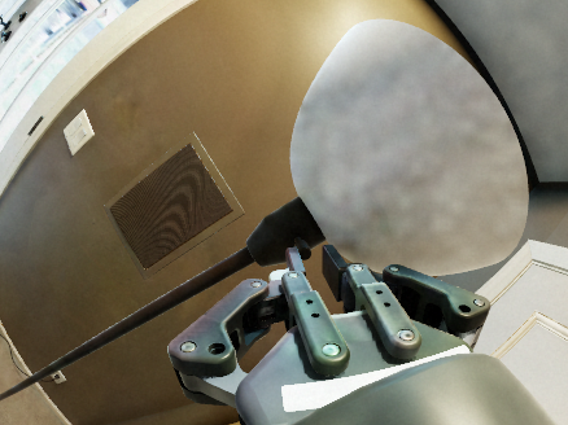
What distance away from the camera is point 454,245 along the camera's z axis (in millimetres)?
144

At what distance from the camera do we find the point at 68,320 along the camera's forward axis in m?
0.694

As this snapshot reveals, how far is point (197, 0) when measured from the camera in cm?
62.4

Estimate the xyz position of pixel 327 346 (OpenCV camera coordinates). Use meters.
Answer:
(0.013, 0.040, 0.071)

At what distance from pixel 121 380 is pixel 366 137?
1.074 meters

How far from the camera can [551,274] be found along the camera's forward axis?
0.345 m

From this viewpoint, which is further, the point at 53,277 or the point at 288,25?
the point at 53,277

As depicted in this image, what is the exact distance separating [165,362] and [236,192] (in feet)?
1.934

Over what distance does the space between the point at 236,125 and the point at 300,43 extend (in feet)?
0.975

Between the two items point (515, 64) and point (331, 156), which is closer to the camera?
point (331, 156)

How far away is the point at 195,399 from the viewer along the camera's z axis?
0.253 ft

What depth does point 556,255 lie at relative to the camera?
0.357 m

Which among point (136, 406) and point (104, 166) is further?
point (136, 406)

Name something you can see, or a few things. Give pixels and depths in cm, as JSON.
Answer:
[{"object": "glass door", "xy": [68, 18], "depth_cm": 63.5}, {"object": "floor lamp", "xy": [378, 171], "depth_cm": 14.3}]

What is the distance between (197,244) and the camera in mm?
670

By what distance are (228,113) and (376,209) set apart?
592mm

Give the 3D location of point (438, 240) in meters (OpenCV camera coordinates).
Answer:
(0.096, 0.016, 0.144)

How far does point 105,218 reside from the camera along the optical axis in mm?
671
